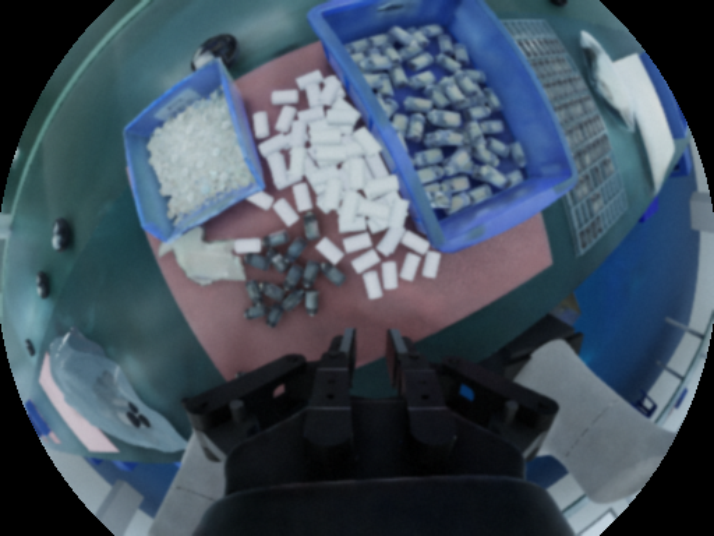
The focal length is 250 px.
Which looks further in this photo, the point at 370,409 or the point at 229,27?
the point at 229,27

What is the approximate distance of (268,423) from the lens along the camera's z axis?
8.3cm

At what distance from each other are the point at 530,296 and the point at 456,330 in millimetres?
111

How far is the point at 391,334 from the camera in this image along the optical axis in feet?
0.460

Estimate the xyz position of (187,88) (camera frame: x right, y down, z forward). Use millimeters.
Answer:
(-156, -165, 149)

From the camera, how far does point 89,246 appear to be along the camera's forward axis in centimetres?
22.0

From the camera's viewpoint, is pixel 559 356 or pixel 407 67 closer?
pixel 407 67

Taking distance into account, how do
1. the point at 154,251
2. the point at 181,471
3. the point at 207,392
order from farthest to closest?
the point at 154,251 → the point at 181,471 → the point at 207,392

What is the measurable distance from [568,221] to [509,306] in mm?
144

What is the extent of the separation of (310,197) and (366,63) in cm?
14.1

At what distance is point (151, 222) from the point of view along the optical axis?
0.170 meters

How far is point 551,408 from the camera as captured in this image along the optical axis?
0.186 feet

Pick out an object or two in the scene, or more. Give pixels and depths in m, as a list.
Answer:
- irregular flat scrap [209,246]: 0.227 m
- small blue bin [151,197]: 0.174 m
- translucent plastic bag [138,423]: 0.275 m
- large blue bin [470,24]: 0.150 m

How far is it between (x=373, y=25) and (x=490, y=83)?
0.139 metres

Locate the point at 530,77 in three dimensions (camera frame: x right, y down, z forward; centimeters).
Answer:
(15.8, -17.3, 13.9)

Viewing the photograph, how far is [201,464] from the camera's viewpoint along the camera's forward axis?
0.557ft

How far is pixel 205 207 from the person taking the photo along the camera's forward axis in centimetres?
20.3

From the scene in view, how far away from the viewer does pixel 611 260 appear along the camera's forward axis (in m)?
1.070
